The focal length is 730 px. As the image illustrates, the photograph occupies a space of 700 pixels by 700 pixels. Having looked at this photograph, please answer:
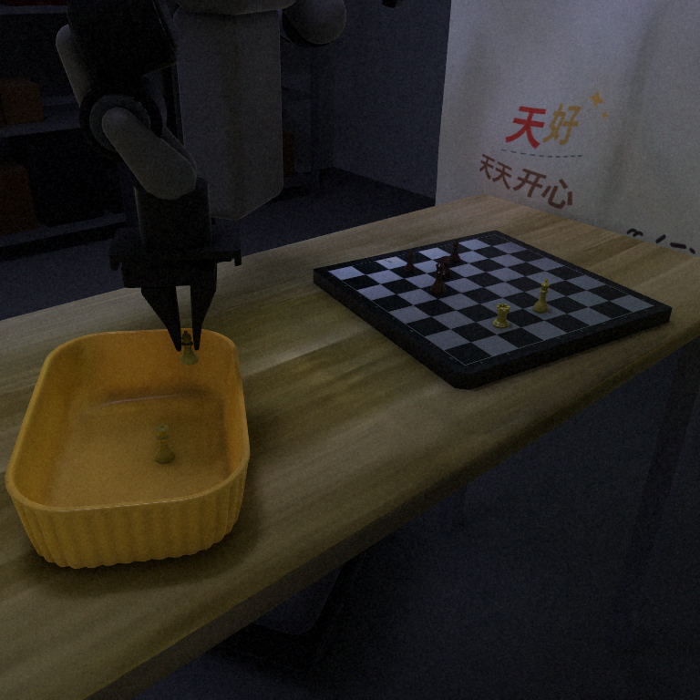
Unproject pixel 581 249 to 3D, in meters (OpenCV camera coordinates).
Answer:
(0.355, -0.154, 1.113)

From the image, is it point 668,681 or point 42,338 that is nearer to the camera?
point 42,338

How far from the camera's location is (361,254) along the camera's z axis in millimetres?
1075

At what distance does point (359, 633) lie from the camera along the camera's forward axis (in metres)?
1.38

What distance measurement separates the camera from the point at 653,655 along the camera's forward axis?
1.34 meters

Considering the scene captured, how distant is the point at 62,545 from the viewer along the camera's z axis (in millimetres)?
496

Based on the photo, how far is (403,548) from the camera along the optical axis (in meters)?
1.58

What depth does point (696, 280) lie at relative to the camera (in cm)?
101.2

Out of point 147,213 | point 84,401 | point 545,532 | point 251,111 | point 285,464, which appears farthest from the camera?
point 545,532

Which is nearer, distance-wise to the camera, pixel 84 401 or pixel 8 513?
pixel 8 513

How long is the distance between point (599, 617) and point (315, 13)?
1.21 metres

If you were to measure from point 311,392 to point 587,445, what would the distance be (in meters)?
1.39

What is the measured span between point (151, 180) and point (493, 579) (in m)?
1.22

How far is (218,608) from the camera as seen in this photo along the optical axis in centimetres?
48.8

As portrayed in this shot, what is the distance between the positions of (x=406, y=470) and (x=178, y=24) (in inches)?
27.10

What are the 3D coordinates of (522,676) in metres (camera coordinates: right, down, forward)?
(0.309, 0.585, 1.300)

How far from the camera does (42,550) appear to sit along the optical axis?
1.669ft
